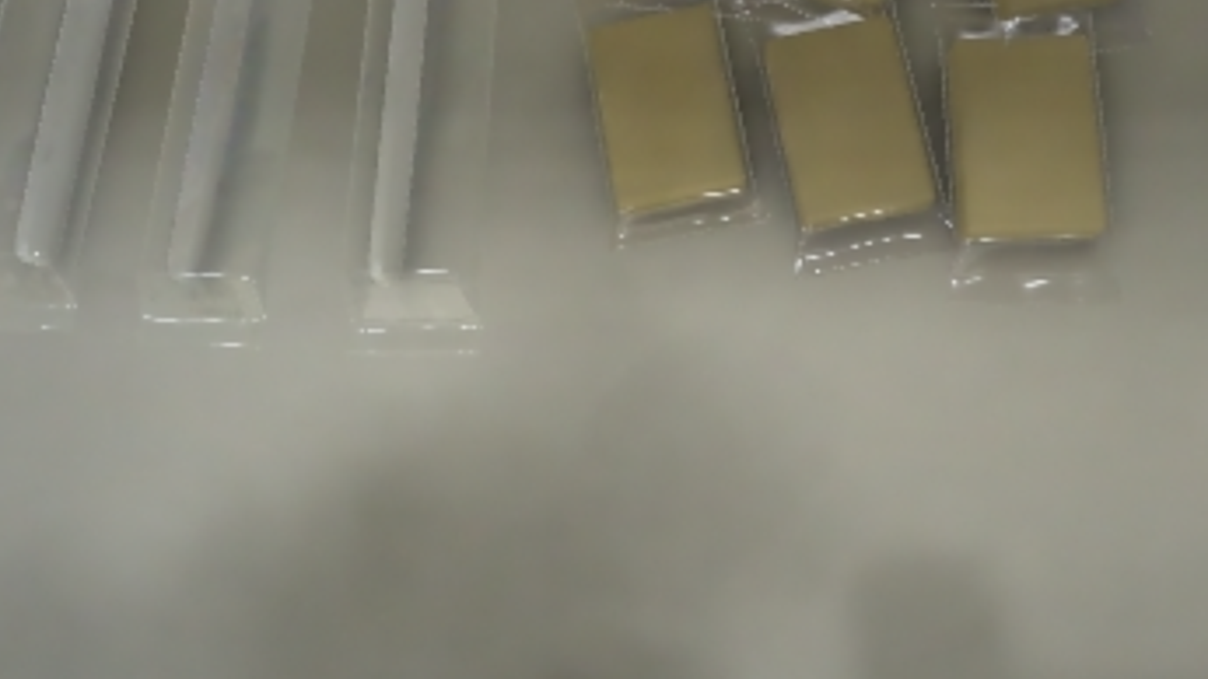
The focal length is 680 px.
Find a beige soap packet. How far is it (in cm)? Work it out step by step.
Pixel: (1017, 246)
Edges: (1020, 38), (1033, 304)
Apparent size = sqrt((1033 - 1020)^2 + (304 - 38)^2) = 266 px
Actual size: about 6.7 cm
Distance from the camera = focal length * actual size / apparent size = 680 * 6.7 / 266 = 17.1 cm
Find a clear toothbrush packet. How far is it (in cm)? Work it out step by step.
Pixel: (425, 239)
Edges: (368, 10), (496, 17)
Apparent size = sqrt((496 - 368)^2 + (17 - 10)^2) = 128 px
Actual size: about 3.4 cm
Distance from the camera = focal length * actual size / apparent size = 680 * 3.4 / 128 = 18.1 cm
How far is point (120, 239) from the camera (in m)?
0.19
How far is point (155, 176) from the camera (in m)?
0.19
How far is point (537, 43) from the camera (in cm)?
19.2
